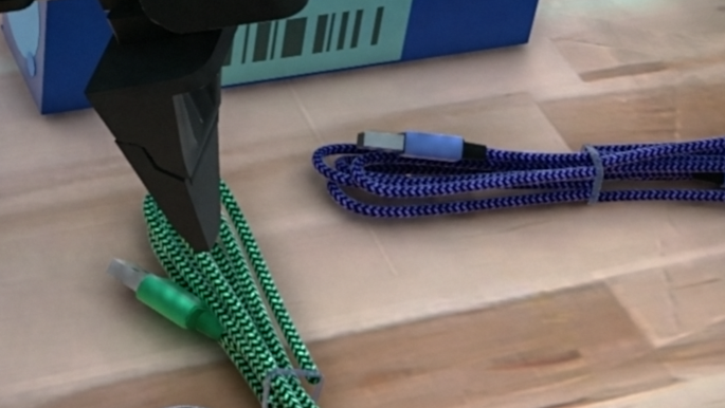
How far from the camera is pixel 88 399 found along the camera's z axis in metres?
0.517

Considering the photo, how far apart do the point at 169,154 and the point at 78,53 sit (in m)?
0.160

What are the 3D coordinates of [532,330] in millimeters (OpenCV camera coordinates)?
(49, 36, 562)

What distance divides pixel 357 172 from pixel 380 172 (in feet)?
0.053

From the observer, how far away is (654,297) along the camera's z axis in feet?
1.902

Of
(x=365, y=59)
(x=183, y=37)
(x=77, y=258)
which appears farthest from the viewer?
(x=365, y=59)

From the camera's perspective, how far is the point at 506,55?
66.1 centimetres

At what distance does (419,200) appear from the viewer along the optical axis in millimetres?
597

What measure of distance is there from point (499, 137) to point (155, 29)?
223 mm

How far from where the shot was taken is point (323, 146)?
598mm

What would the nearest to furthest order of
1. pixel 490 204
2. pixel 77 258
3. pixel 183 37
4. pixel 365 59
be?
pixel 183 37 → pixel 77 258 → pixel 490 204 → pixel 365 59

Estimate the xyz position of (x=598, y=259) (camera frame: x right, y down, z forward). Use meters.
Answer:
(0.071, 0.017, 0.589)

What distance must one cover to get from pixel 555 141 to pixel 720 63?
82 millimetres

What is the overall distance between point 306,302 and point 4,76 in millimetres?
130

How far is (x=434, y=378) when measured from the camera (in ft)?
1.775

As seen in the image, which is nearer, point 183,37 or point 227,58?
point 183,37

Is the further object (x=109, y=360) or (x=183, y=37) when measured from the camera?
(x=109, y=360)

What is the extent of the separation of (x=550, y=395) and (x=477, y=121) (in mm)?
120

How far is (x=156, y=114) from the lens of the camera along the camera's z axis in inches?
16.66

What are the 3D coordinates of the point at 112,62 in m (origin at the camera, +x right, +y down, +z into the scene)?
(-0.054, -0.030, 0.425)

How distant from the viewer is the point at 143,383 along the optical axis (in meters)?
0.524

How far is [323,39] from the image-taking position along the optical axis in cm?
62.5
